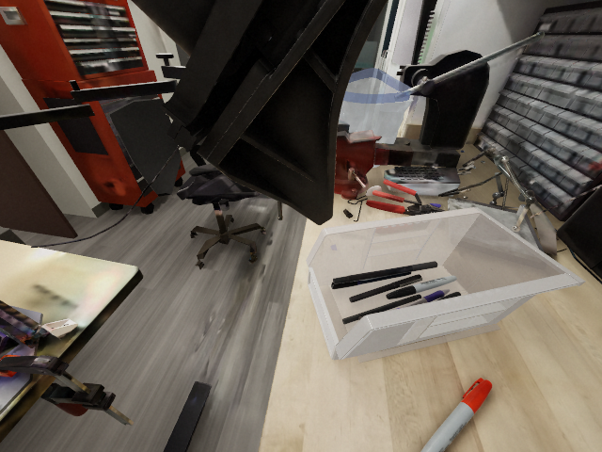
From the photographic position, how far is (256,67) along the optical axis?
0.255 feet

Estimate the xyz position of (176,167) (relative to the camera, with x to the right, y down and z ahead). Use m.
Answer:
(-0.800, -0.374, 1.384)

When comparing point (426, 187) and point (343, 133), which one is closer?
point (343, 133)

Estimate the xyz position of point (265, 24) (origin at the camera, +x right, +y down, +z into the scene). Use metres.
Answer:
(-0.012, -0.067, 0.075)

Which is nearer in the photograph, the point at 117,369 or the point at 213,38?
the point at 213,38

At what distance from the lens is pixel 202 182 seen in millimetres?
1199

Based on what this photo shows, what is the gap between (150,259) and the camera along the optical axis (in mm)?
1589

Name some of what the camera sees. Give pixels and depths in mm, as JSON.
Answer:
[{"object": "translucent container", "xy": [487, 285], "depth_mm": 358}, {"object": "thin black stick pen", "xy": [346, 320], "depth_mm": 330}, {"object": "red-capped marker", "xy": [445, 440], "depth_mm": 237}]

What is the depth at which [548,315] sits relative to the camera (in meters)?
0.369

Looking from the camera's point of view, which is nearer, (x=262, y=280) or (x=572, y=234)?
(x=572, y=234)

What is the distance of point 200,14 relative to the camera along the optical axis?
74mm

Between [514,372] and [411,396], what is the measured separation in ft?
0.478

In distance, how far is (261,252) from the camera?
1.696m

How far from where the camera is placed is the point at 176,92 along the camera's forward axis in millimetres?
82

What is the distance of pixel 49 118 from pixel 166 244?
1.426m

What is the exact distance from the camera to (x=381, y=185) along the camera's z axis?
66.6 cm

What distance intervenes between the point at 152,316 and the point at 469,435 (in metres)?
1.492

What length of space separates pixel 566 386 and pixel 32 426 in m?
1.691
